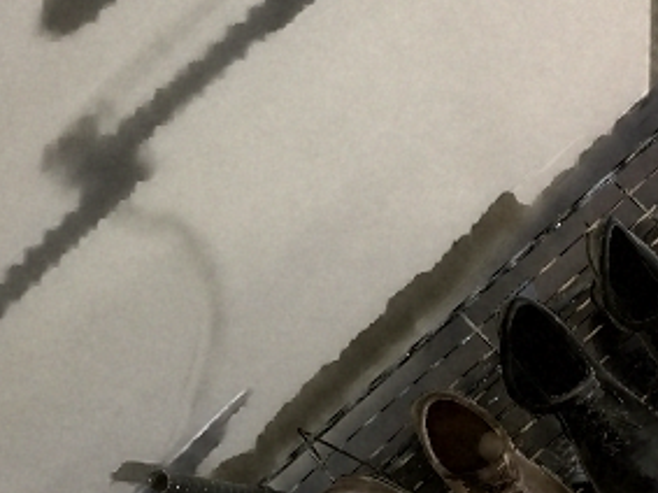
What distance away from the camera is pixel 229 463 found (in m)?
1.294

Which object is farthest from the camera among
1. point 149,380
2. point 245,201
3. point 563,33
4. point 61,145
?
point 563,33

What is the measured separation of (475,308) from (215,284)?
671mm

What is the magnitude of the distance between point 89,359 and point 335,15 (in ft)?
1.066

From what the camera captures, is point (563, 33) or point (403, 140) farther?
point (563, 33)

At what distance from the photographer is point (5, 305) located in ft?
2.399

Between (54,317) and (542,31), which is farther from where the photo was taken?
(542,31)

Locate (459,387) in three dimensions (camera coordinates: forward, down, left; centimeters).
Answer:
(181.0, 22.3, -20.6)

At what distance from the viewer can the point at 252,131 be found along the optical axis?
78.8 cm

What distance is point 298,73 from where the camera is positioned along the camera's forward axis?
775 millimetres

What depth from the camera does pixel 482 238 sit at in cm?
132.9

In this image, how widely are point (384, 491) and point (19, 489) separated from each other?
0.438m

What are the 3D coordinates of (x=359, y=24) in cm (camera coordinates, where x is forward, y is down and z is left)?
(78.3, -15.2, -2.1)

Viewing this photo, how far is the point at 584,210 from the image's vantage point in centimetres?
154.6

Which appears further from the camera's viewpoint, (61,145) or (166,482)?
(166,482)

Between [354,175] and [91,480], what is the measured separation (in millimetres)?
377

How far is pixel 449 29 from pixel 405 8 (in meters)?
0.081

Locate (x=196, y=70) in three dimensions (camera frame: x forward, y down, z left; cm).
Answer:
(68.9, -10.6, 8.0)

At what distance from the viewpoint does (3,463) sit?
2.929 ft

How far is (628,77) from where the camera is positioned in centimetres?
126.9

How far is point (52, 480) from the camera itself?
982 mm

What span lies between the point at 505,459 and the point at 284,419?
10.78 inches

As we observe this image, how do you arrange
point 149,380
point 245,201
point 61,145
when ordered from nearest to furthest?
point 61,145
point 245,201
point 149,380
